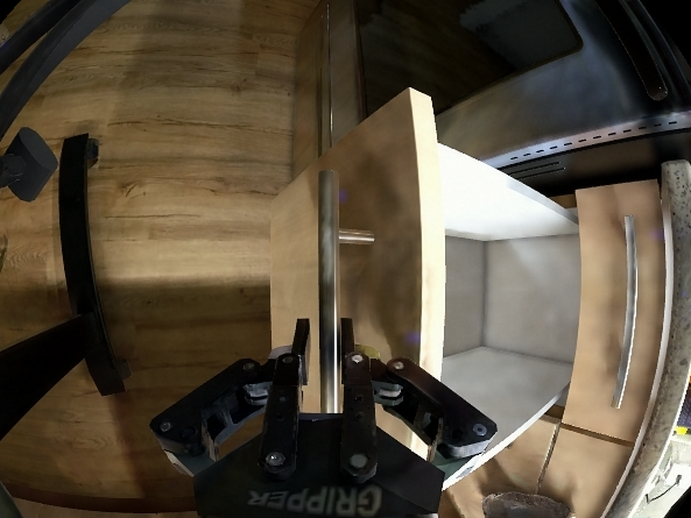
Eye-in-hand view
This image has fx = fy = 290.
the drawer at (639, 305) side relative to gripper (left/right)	right
